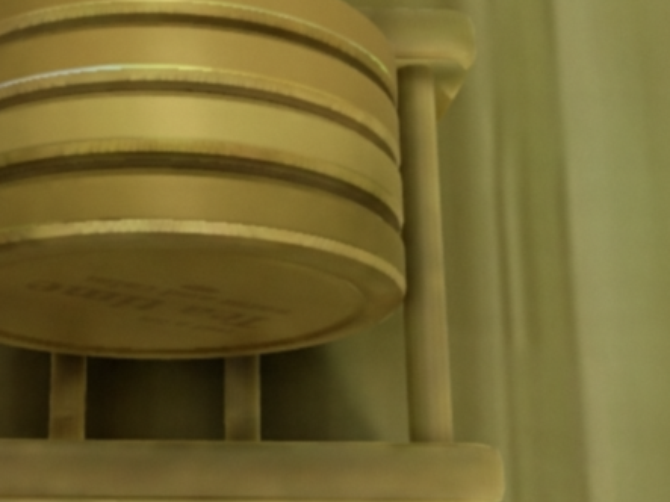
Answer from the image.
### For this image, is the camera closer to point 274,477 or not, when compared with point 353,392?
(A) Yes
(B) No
A

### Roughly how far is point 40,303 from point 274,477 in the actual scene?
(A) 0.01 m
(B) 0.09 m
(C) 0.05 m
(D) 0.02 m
C

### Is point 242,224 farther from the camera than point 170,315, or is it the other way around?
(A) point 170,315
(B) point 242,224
A

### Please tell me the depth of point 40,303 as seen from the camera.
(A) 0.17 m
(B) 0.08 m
A

